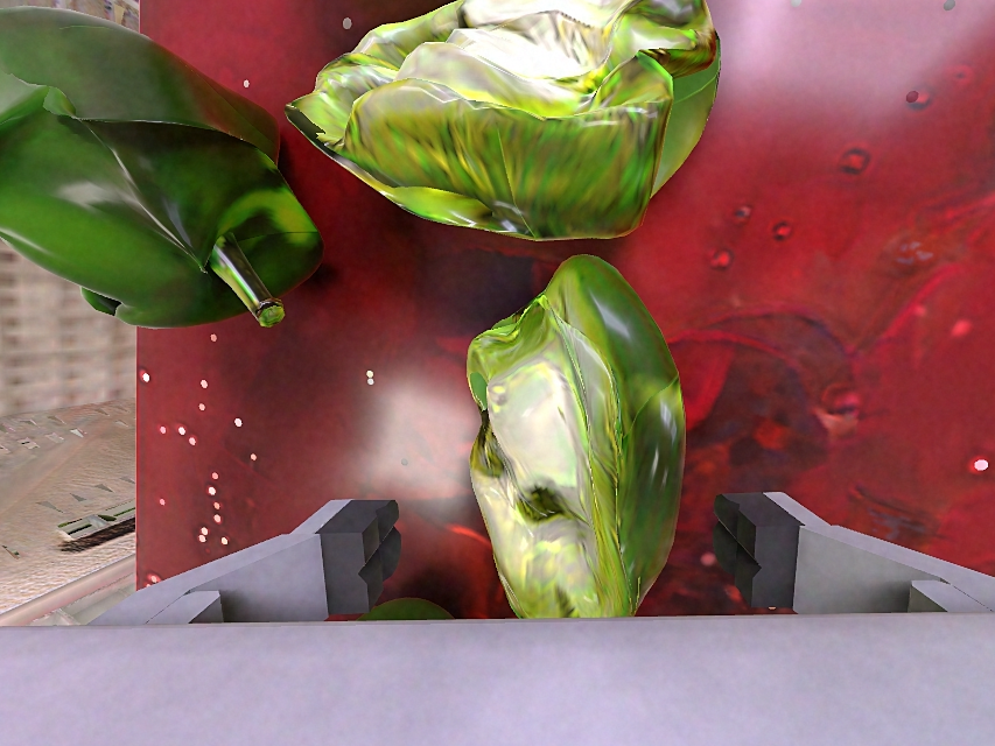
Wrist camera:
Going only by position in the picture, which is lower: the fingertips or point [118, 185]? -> The fingertips.
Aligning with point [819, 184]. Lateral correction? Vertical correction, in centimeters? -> Right: 7.9 cm and up: 9.0 cm.
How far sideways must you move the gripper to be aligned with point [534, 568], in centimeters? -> Left: 0.6 cm.
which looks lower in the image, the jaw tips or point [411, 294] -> The jaw tips.
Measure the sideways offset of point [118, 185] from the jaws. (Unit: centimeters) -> Left: 10.4 cm.
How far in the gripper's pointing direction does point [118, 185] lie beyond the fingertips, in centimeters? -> About 0.6 cm.
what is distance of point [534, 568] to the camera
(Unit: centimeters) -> About 10.9 cm.
